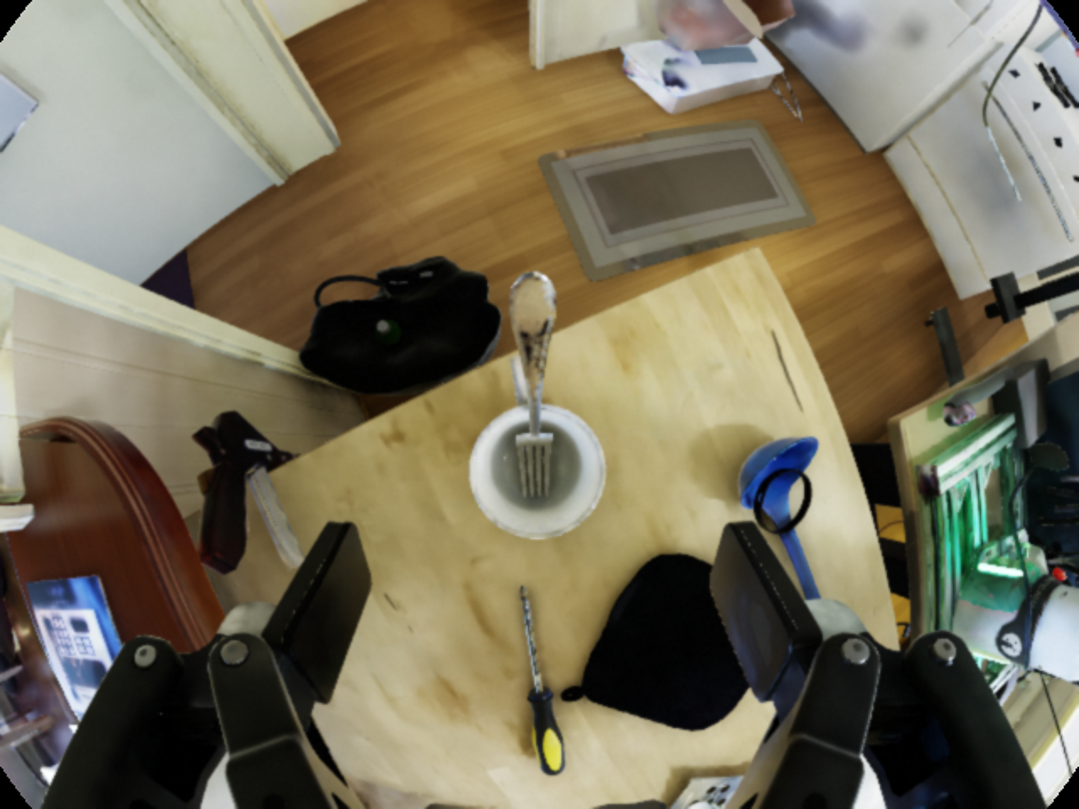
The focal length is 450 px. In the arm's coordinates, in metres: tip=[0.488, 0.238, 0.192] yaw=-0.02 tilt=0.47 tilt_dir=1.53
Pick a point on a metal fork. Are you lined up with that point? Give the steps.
Metal fork: at (530, 295)
Spot straight below the gripper: (537, 470)
Error right in the image ≈ -0.004 m
Error up in the image ≈ 0.088 m
Image right, in the arm's axes = (cos(yaw), sin(yaw)) = (cos(-0.02), sin(-0.02)) = (1.000, -0.020)
Image up, in the arm's axes = (-sin(yaw), cos(yaw)) = (0.020, 1.000)
Move = error right · image right + error up · image up = -0.004 · (1.000, -0.020) + 0.088 · (0.020, 1.000) = (-0.002, 0.088) m
Target = tip + move = (0.488, 0.238) + (-0.002, 0.088) = (0.486, 0.326) m
Length of the move = √((-0.002)² + 0.088²) = 0.088 m
Lined up (within 0.02 m)? 0.088 ≥ 0.02, so no
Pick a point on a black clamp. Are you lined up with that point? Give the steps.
Black clamp: at (240, 444)
Spot straight below the gripper: (537, 470)
Error right in the image ≈ -0.261 m
Error up in the image ≈ 0.016 m
Image right, in the arm's axes = (cos(yaw), sin(yaw)) = (cos(-0.02), sin(-0.02)) = (1.000, -0.020)
Image up, in the arm's axes = (-sin(yaw), cos(yaw)) = (0.020, 1.000)
Move = error right · image right + error up · image up = -0.261 · (1.000, -0.020) + 0.016 · (0.020, 1.000) = (-0.261, 0.021) m
Target = tip + move = (0.488, 0.238) + (-0.261, 0.021) = (0.227, 0.259) m
Length of the move = √((-0.261)² + 0.021²) = 0.262 m
Lined up (within 0.02 m)? 0.262 ≥ 0.02, so no
